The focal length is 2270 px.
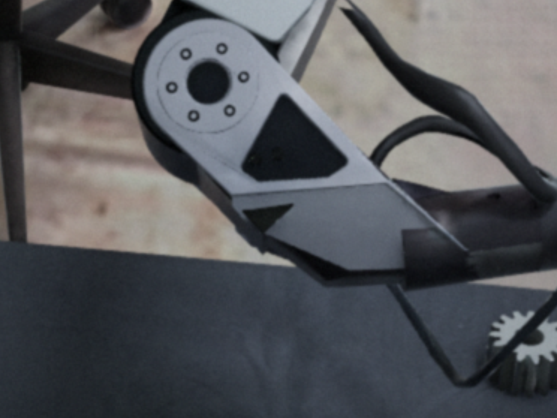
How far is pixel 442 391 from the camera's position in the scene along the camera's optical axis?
3.888 feet

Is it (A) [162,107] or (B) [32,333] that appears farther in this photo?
(B) [32,333]

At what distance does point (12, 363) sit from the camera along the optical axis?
46.70 inches

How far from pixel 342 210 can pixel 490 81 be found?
83.28 inches

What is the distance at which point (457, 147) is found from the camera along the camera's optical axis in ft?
9.604

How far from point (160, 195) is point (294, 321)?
5.237 ft

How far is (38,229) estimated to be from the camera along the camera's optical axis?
2.744 meters

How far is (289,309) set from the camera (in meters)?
1.233

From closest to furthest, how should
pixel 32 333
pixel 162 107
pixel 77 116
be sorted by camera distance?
pixel 162 107, pixel 32 333, pixel 77 116

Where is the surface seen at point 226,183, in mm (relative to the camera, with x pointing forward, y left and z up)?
(958, 22, 11)

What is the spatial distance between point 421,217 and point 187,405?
24.7cm

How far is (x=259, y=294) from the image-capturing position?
48.89 inches

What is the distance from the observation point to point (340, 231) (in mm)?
966

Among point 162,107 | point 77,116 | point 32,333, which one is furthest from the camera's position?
point 77,116

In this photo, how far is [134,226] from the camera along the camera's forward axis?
2.758m

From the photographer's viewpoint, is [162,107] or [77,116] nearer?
[162,107]

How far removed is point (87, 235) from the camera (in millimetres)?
2739

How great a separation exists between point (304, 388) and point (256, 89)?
0.261 m

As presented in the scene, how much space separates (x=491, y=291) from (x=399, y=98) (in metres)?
1.769

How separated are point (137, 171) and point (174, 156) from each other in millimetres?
1874

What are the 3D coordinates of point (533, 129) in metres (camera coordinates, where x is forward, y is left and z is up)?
(2.969, -0.335, 0.104)

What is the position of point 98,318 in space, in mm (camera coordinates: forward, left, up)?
(1219, 97, -58)
